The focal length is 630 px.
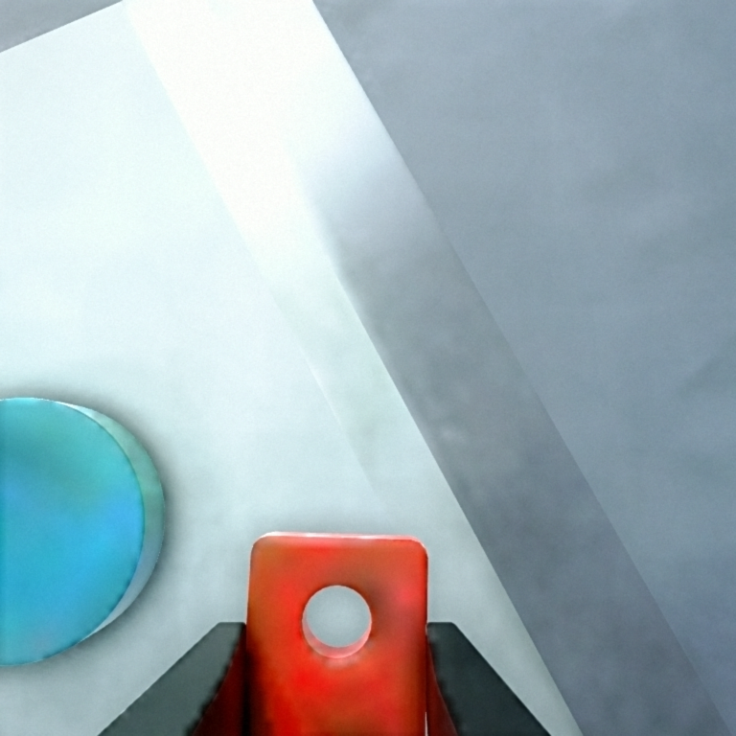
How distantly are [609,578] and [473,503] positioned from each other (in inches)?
1.30

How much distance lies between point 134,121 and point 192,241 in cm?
3.4

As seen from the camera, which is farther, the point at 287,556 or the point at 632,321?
the point at 632,321

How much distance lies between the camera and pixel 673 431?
0.465ft

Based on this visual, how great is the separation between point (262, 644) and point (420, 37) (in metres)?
0.140

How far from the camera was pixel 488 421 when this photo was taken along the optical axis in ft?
0.466

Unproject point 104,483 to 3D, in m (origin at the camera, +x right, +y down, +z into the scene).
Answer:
(-0.052, 0.023, 0.126)

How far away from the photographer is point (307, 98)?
15.4 cm

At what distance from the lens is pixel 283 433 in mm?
142

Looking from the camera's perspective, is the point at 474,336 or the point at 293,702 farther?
the point at 474,336

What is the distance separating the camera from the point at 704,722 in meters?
0.133

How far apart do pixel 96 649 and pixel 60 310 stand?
0.246ft

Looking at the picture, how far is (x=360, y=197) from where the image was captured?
150mm

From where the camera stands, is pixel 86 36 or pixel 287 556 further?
pixel 86 36

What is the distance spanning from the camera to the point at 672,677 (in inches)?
5.28

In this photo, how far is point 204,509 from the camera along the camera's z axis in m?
0.139

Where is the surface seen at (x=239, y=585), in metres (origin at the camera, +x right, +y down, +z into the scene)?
(-0.028, 0.047, 0.137)

